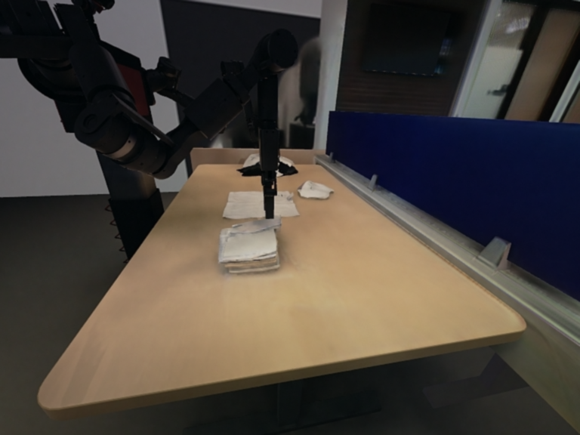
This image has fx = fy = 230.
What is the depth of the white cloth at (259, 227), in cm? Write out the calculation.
Physical size ~ 15.0 cm
Edges: (230, 234), (281, 222)
Size in pixels = sqrt((281 - 230)**2 + (234 - 222)**2) = 52 px
Depth = focal length * physical size / size in pixels = 230 * 15.0 / 52 = 66.3 cm
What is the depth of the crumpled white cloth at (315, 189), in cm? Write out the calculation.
Physical size ~ 19.1 cm
Edges: (297, 188), (333, 190)
Size in pixels = sqrt((333 - 297)**2 + (190 - 188)**2) = 36 px
Depth = focal length * physical size / size in pixels = 230 * 19.1 / 36 = 122.0 cm
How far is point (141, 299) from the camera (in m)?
0.500
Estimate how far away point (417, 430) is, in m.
0.898
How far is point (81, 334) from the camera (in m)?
0.419
